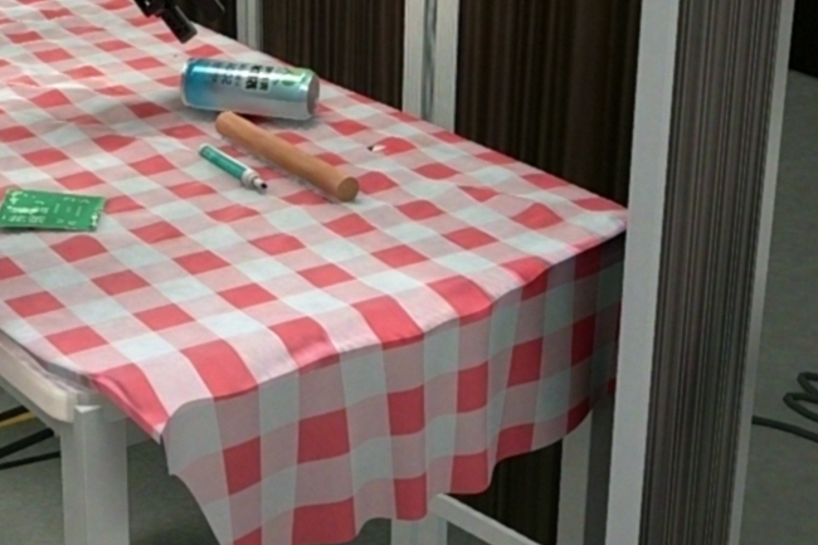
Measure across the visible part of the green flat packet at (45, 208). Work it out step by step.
True size ≈ 9.6 cm
Edges: (0, 207), (101, 211)
Apparent size = √((101 - 0)² + (211 - 207)²) = 101 px
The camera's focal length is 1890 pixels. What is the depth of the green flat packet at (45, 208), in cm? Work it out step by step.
Distance = focal length · true size / apparent size = 1890 · 9.6 / 101 = 179.6 cm
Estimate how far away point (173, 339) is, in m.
1.577
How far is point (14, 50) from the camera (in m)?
2.311
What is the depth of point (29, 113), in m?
2.089
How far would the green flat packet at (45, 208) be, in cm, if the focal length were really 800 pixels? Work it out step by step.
Distance = focal length · true size / apparent size = 800 · 9.6 / 101 = 76.0 cm
